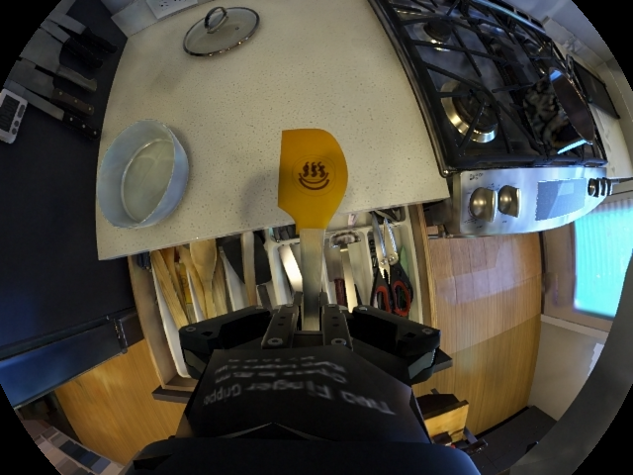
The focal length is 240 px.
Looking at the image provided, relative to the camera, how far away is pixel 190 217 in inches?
13.61

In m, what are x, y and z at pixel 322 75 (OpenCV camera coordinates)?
(0.011, -0.285, 0.357)

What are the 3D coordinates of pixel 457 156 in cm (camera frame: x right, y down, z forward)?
(21.7, -12.4, 31.2)

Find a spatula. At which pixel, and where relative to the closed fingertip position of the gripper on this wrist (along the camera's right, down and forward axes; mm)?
(305, 201), offset (-6, -84, 8)

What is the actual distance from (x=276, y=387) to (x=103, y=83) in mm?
697

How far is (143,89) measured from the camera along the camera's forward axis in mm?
353

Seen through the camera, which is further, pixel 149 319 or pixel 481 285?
pixel 481 285

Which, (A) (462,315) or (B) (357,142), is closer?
(B) (357,142)

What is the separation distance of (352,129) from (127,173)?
0.414 metres

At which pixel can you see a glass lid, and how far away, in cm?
(207,42), 33.9 cm

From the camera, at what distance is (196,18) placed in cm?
36.2

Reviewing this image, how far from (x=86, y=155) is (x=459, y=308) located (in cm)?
175.2

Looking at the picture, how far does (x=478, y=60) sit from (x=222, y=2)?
0.672m

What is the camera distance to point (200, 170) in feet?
1.143

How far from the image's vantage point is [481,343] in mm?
1242

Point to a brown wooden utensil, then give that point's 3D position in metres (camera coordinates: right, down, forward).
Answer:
(174, 268), at (-0.301, 0.066, 0.446)

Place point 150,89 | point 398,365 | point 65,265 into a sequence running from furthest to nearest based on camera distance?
1. point 150,89
2. point 65,265
3. point 398,365

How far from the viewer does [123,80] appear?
354 mm

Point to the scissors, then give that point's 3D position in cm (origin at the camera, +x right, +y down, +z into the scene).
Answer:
(380,244), at (12.3, 1.4, 45.1)

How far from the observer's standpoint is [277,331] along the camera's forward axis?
0.328 feet

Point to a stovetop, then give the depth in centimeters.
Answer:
[435, 103], 31.8 centimeters

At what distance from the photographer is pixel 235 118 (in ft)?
1.156

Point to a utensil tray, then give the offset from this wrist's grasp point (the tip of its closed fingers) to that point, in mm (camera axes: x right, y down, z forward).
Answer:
(169, 329), offset (-335, 157, 264)
